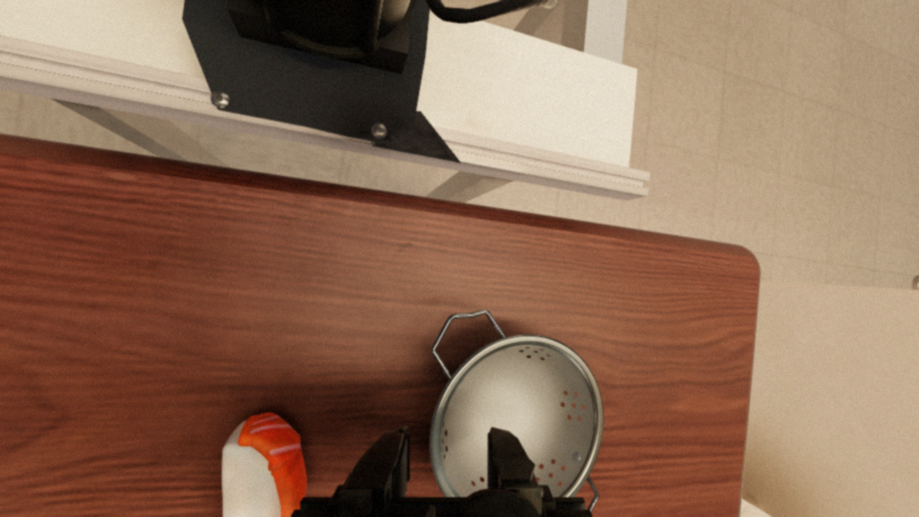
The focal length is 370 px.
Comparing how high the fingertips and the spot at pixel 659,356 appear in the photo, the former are lower.
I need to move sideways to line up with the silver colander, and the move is 1.5 inches to the right.
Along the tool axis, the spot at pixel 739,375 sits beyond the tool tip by 4.6 inches.
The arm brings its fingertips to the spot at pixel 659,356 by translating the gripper 5.8 inches to the right, 0.9 inches up and 3.7 inches forward.
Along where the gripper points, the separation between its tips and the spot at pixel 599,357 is 3.1 inches.
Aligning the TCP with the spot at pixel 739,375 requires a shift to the right.
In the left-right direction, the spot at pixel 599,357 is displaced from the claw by 3.9 inches to the right.
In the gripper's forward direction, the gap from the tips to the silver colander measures 1.9 inches.
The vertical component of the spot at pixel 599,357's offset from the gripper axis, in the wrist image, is 1.0 inches up.
